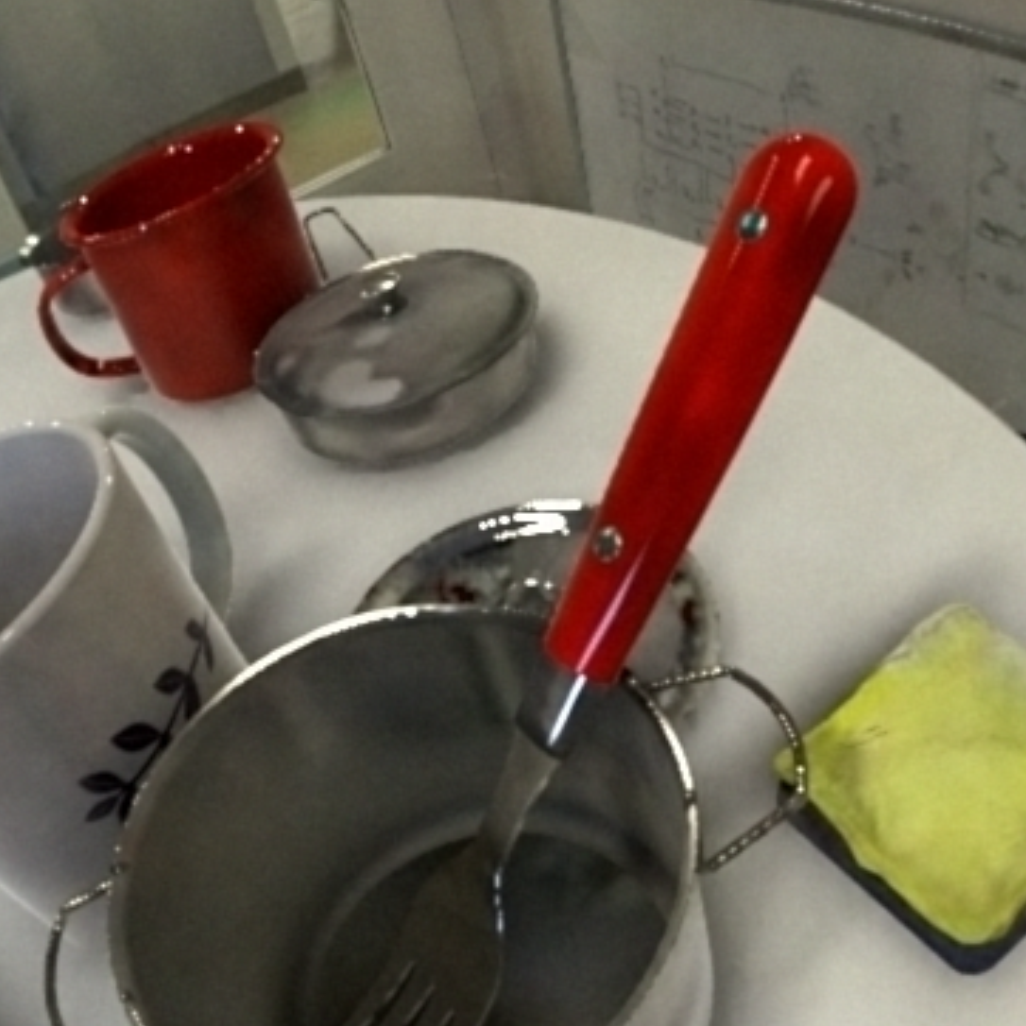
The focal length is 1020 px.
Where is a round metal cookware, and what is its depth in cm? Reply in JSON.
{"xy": [316, 367], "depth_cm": 30.7}
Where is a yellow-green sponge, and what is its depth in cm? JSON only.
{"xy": [987, 755], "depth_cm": 18.7}
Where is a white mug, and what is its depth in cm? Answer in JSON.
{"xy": [4, 724], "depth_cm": 16.1}
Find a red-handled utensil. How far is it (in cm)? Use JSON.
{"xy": [641, 505], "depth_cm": 14.3}
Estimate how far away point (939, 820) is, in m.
0.18
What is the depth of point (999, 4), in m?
0.76
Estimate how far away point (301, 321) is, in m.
0.33
